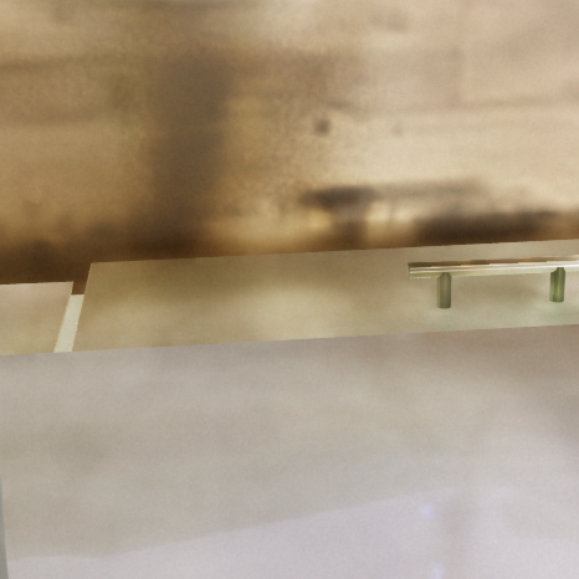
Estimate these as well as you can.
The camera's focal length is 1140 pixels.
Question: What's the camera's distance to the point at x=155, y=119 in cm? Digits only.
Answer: 102.0

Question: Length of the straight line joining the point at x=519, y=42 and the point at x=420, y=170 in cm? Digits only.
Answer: 14.3

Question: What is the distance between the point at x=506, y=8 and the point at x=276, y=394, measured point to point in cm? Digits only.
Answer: 80.7

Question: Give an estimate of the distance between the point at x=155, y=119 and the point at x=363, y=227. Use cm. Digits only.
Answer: 21.4

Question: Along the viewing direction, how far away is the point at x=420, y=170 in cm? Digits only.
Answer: 105.8

